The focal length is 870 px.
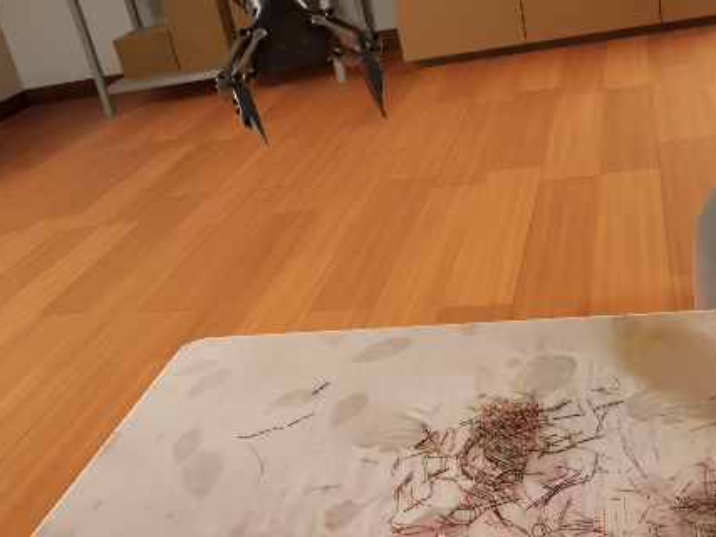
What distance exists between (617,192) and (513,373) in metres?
1.151

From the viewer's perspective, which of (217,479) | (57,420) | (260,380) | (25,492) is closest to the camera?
(217,479)

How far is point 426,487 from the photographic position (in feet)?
2.087

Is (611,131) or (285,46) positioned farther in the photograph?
(611,131)

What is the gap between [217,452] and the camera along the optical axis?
73.3cm

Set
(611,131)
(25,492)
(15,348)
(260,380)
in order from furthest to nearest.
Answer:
(611,131) > (15,348) > (25,492) > (260,380)

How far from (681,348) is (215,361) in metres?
0.440

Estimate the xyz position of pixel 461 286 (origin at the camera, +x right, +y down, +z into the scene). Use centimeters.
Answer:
(18.7, 3.2, 156.8)

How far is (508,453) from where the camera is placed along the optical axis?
25.58 inches

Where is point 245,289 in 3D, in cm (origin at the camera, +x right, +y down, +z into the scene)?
(-22.6, 4.2, 175.4)

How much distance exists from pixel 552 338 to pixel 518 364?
0.049 metres

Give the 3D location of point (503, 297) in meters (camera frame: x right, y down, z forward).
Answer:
(0.251, 0.050, 1.496)

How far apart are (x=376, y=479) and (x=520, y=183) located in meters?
1.381

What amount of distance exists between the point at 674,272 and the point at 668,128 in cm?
73.1

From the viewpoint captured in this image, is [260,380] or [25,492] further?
[25,492]

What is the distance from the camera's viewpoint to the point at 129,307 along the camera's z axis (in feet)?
5.887

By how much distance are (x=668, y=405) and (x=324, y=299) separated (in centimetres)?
102.3

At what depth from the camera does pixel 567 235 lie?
1660 millimetres

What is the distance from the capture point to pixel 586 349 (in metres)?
0.751

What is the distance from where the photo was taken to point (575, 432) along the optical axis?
656 mm

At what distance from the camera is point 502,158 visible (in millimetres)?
2118

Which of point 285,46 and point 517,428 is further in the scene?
point 285,46

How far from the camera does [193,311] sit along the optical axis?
1715 millimetres
